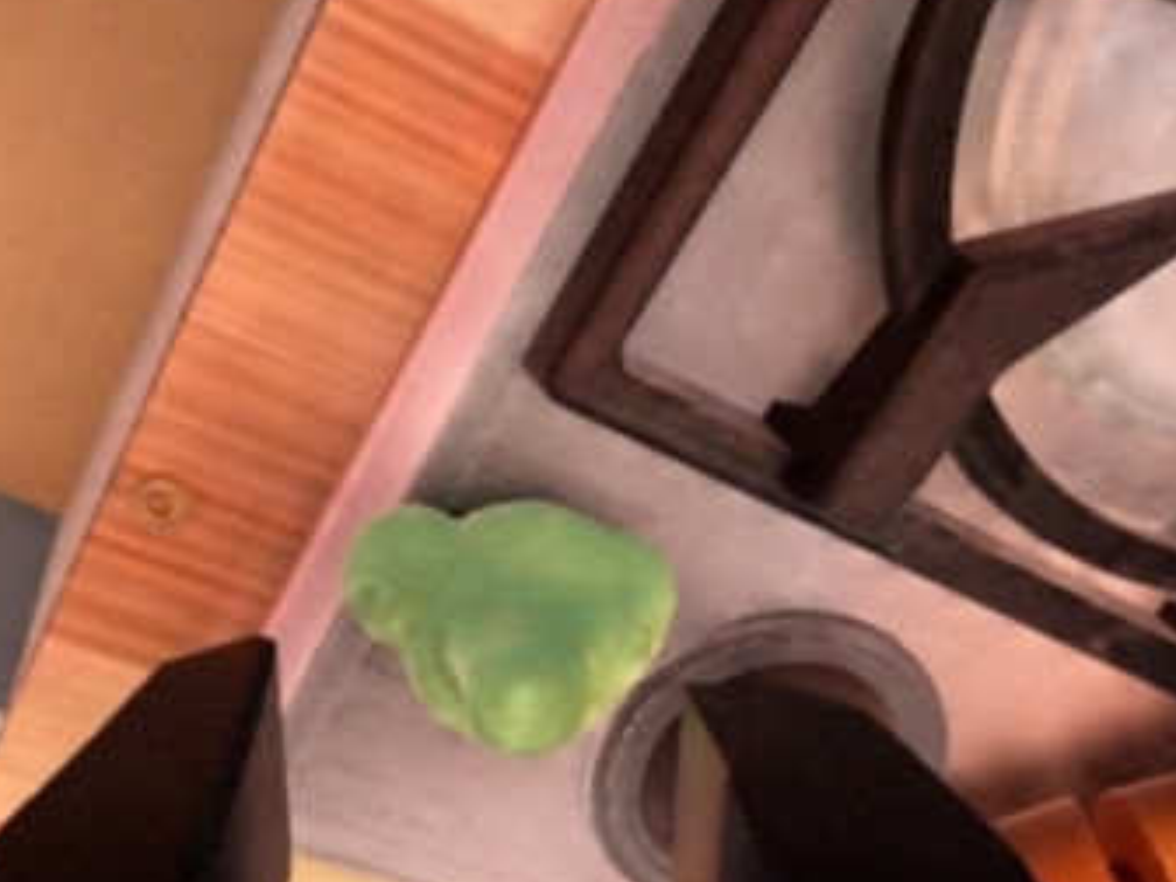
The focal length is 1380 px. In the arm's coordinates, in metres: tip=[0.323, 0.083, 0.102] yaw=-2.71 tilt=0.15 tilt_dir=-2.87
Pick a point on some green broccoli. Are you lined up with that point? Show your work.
Green broccoli: at (484, 614)
Where the gripper would land: (480, 692)
Error right in the image ≈ 0.002 m
Error up in the image ≈ 0.000 m
Image right, in the arm's axes = (cos(yaw), sin(yaw)) = (cos(-2.71), sin(-2.71)) = (-0.908, -0.418)
Image up, in the arm's axes = (-sin(yaw), cos(yaw)) = (0.418, -0.908)
Move = error right × image right + error up × image up = 0.002 × (-0.908, -0.418) + 0.000 × (0.418, -0.908) = (-0.002, -0.001) m
Target = tip + move = (0.323, 0.083) + (-0.002, -0.001) = (0.321, 0.082) m
Distance to move = √((-0.002)² + (-0.001)²) = 0.002 m
Lined up (within 0.02 m)? 0.002 < 0.02, so yes
